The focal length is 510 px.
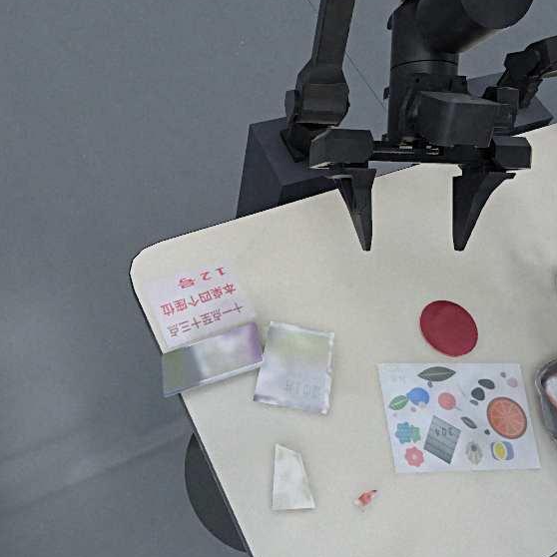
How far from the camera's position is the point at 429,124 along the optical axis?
38.7cm

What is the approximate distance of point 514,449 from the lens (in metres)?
0.674

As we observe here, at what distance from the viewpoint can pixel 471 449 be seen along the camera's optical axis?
66.5 centimetres

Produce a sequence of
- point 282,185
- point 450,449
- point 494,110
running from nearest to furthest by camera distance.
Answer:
point 494,110
point 450,449
point 282,185

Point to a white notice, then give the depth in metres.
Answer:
[178,295], 0.704 metres

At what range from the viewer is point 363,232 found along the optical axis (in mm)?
447

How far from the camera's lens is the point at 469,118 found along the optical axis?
374 millimetres

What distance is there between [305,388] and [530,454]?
0.311 metres

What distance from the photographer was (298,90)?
2.488ft

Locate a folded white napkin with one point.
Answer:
[293,480]

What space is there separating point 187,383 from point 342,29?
0.512 metres

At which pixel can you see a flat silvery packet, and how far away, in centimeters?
(294, 376), 66.6 centimeters

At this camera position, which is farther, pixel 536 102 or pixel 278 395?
pixel 536 102

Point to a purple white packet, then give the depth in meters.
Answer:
(185, 376), 0.635 meters

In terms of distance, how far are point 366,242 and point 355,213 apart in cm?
2.7

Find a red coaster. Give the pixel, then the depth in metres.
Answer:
(445, 334), 0.740 metres

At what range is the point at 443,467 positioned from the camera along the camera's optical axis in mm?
647

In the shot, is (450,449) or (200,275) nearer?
(450,449)

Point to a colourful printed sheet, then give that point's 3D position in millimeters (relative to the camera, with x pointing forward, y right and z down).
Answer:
(439, 438), at (665, 211, 210)

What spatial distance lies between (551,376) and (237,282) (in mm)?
470

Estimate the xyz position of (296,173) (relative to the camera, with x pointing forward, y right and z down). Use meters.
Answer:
(0.851, 0.030, -0.174)

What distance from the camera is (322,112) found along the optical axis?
759mm

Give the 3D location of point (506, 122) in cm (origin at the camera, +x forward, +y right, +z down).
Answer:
(38.2, 16.8, -11.5)
